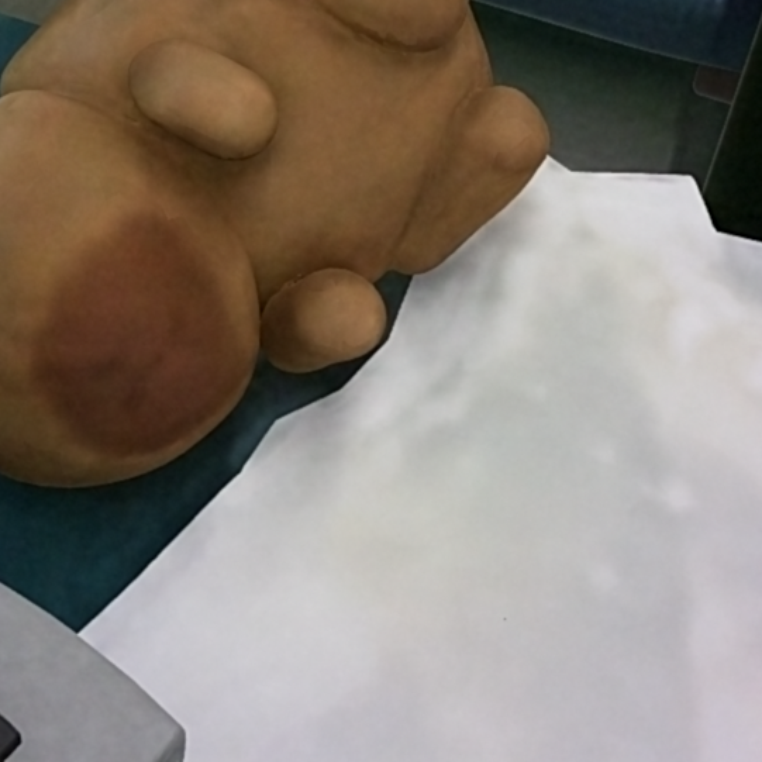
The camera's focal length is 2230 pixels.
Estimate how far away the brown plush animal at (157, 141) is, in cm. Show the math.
True size ≈ 13.7 cm
Edges: (42, 23), (365, 353)
Size in pixels = √((365 − 42)² + (353 − 23)²) = 462 px
Depth = focal length × true size / size in pixels = 2230 × 13.7 / 462 = 66.1 cm
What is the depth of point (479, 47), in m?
0.681
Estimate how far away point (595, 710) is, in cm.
64.5
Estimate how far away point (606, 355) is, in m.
0.709
